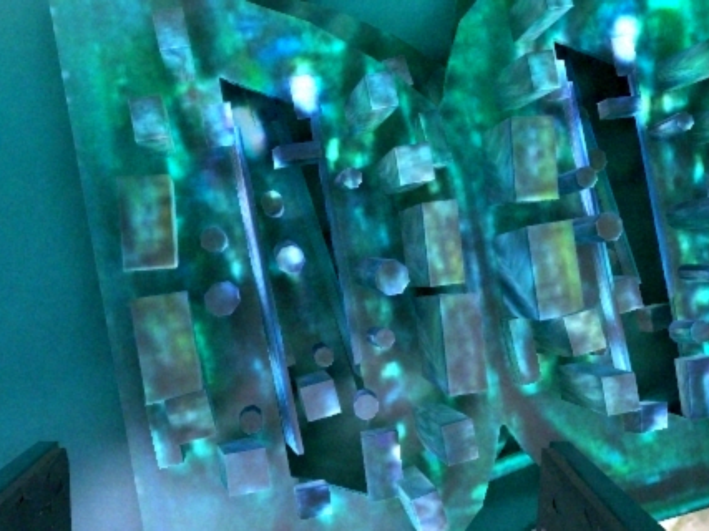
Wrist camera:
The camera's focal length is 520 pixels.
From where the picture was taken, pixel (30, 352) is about 5 inches away.
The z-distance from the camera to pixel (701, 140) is 6 inches.
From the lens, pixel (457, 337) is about 4 inches away.
